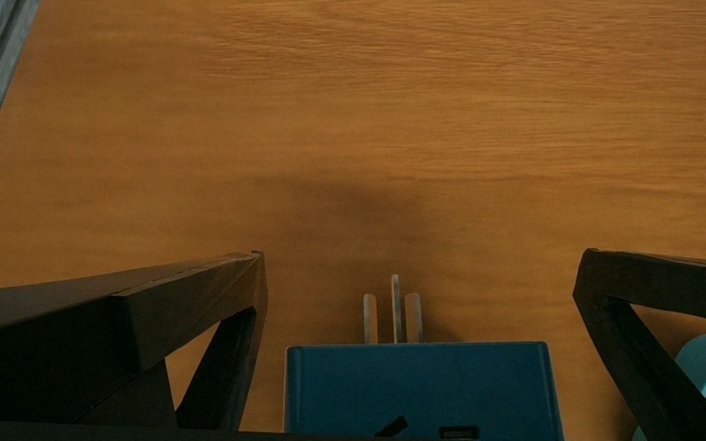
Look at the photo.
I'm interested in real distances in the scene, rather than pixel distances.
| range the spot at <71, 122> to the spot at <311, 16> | 4.8 inches. |
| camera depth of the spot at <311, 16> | 7.9 inches. |
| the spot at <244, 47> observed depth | 7.6 inches. |
